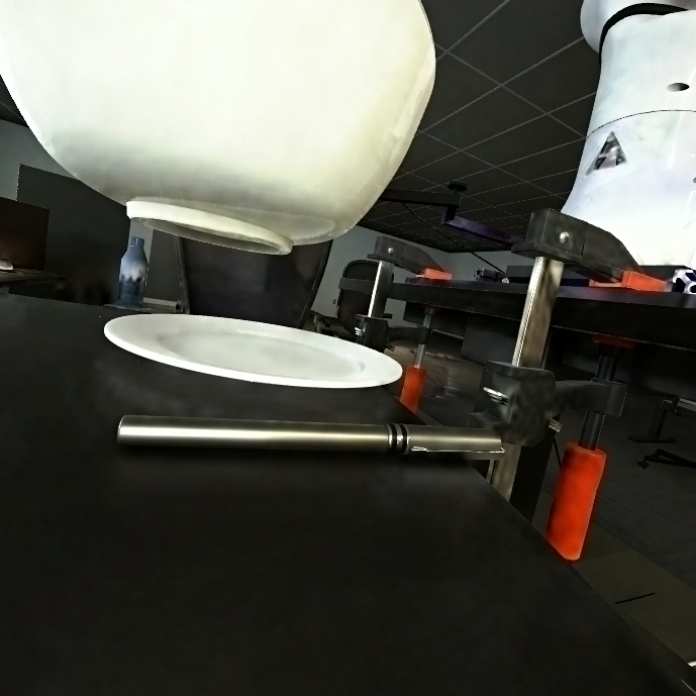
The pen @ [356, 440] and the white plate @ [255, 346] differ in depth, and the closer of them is the pen.
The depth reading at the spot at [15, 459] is 92 mm.
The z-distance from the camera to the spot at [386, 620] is 65 mm.
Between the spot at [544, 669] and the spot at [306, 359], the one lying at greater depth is the spot at [306, 359].
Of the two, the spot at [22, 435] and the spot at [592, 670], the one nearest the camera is the spot at [592, 670].
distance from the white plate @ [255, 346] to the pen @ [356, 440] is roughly 164 mm
